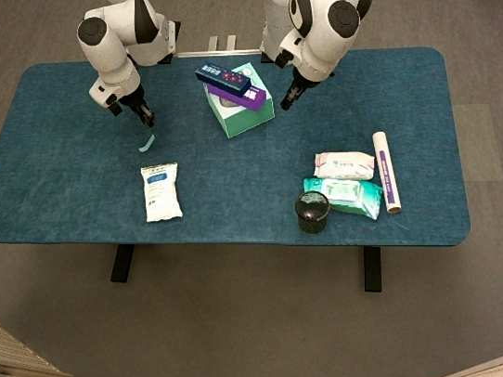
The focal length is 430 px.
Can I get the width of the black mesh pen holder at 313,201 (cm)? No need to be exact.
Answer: approximately 8 cm
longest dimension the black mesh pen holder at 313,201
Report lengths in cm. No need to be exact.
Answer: approximately 13 cm
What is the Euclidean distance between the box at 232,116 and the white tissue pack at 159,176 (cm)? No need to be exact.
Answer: approximately 29 cm
